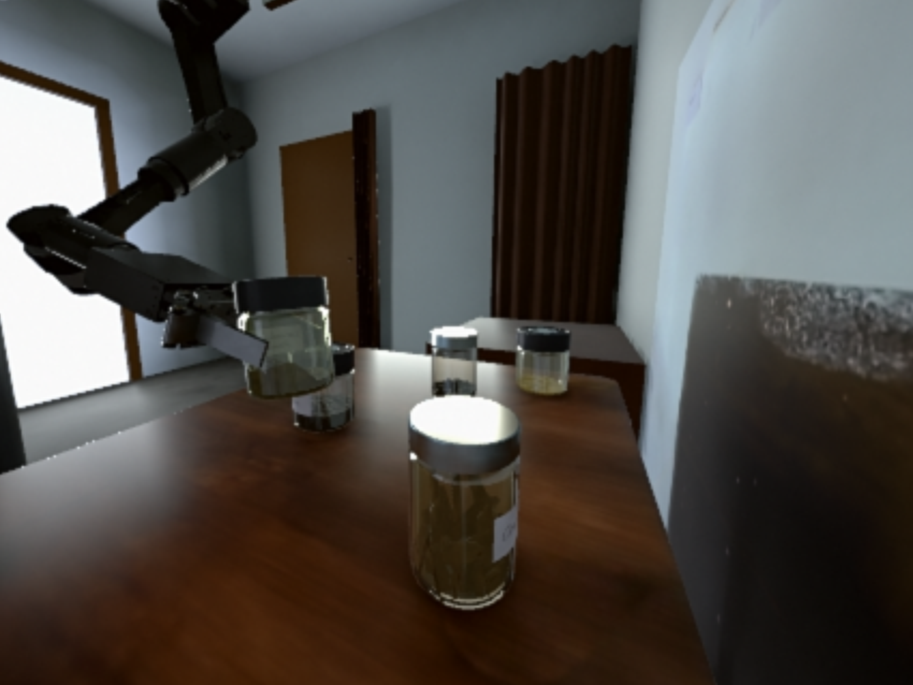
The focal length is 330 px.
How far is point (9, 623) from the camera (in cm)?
20.3
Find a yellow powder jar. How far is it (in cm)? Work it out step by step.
Location: (546, 376)
Opposite edges: (541, 394), (542, 352)
Size in pixels = sqrt((542 - 541)^2 + (394 - 352)^2) = 42 px
Real size: about 7.3 cm
Depth = focal length * real size / size in pixels = 330 * 7.3 / 42 = 57.4 cm
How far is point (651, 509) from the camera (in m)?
0.30
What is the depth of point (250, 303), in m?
0.29
